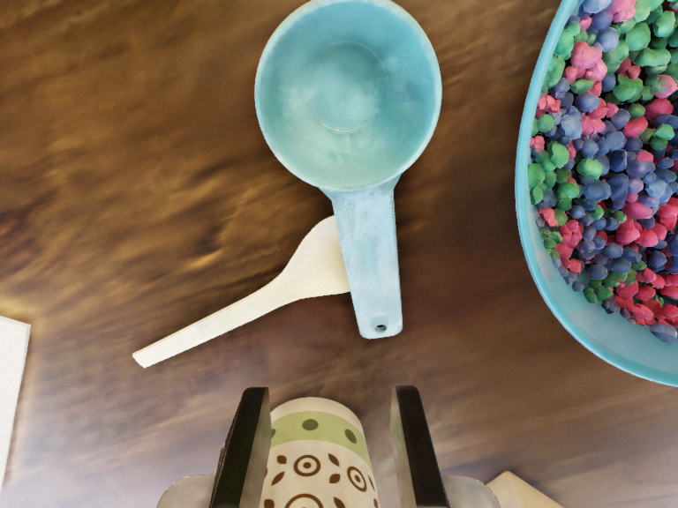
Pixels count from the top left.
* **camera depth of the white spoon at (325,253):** 19 centimeters
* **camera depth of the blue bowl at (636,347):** 14 centimeters
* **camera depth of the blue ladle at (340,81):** 16 centimeters
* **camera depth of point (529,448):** 24 centimeters
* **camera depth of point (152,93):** 16 centimeters
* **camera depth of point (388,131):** 16 centimeters
